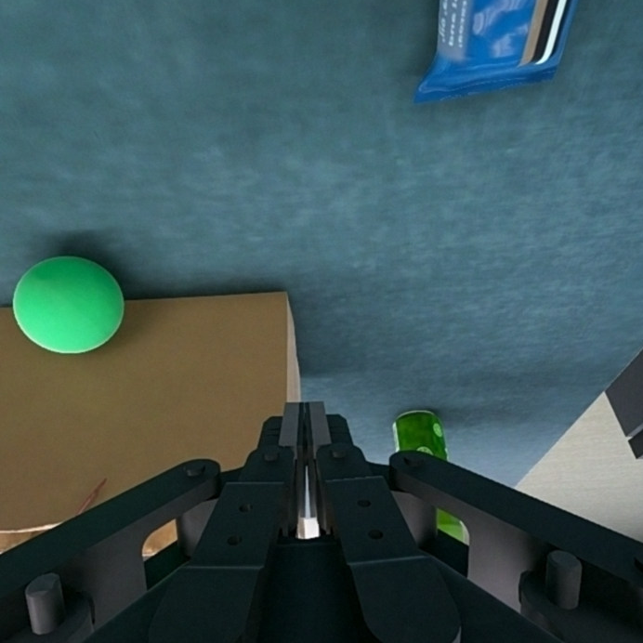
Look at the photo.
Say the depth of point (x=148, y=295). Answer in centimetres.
33 cm
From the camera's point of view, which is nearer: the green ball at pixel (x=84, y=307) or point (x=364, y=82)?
Point (x=364, y=82)
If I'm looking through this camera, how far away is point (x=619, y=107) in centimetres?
23 cm
